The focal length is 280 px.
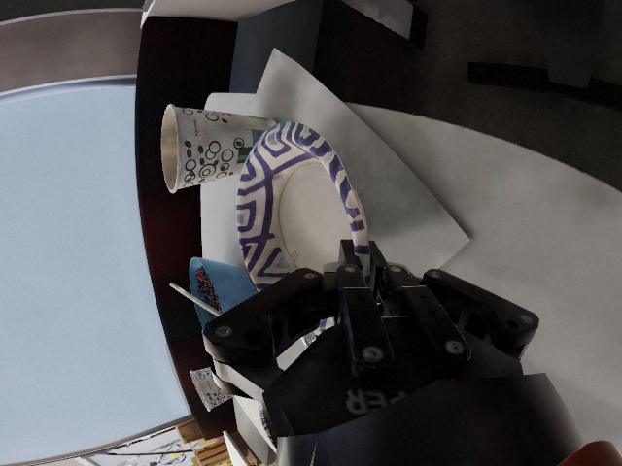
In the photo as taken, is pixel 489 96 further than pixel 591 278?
Yes

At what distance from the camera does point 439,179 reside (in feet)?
0.547

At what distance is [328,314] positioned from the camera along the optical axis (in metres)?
0.122

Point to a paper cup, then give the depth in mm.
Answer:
(192, 147), 219 mm

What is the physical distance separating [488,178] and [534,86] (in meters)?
0.735

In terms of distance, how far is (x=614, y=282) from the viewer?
3.33 inches

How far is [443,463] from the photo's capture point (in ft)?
0.085

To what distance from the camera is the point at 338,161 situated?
5.42 inches

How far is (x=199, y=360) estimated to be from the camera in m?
1.418

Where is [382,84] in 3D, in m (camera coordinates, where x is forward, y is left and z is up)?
(0.768, -0.222, 0.461)

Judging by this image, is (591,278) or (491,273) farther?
(491,273)

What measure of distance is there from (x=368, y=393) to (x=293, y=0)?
824 mm

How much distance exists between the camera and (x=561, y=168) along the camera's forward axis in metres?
0.104

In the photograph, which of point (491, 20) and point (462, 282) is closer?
point (462, 282)

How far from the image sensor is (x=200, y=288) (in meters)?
0.478

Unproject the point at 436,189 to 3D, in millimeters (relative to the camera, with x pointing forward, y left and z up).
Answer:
(170, -83, 28)

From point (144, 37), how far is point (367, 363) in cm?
105.9

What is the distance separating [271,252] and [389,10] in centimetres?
83.7
